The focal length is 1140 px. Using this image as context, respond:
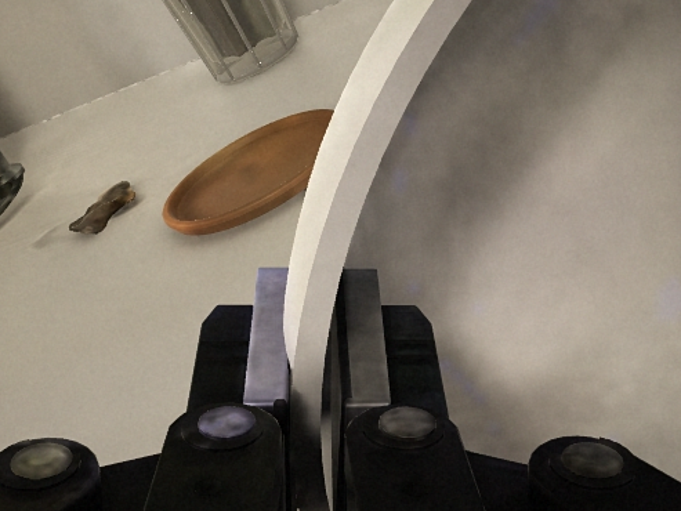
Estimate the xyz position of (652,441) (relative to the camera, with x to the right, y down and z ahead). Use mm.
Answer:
(61, 36, 222)

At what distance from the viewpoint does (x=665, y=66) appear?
7.42 inches

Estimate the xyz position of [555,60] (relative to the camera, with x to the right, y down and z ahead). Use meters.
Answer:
(0.033, -0.030, 0.178)

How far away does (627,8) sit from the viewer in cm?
18.0

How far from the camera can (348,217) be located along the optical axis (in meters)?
0.126

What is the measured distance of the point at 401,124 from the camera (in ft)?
0.538

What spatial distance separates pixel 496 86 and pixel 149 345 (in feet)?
0.990

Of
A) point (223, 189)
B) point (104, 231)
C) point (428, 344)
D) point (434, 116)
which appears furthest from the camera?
point (104, 231)

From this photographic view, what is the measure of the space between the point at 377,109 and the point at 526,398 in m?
0.099

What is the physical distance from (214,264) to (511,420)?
300mm

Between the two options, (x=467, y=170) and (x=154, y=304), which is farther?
(x=154, y=304)

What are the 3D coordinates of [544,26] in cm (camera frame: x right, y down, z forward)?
(3.1, -3.5, 17.4)

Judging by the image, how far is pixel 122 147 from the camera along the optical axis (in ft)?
2.395

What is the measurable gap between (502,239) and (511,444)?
41mm

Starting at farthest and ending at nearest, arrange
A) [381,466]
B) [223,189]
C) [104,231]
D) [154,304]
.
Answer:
[104,231]
[223,189]
[154,304]
[381,466]

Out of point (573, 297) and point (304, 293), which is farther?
point (573, 297)

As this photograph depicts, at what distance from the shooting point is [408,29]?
12.2 cm

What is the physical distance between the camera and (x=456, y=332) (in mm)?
192

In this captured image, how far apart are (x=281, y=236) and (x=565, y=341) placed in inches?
11.27

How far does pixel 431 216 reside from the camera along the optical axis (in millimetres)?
179

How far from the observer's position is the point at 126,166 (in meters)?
0.688

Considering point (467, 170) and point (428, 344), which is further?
point (467, 170)

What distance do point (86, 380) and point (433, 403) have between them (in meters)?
0.342
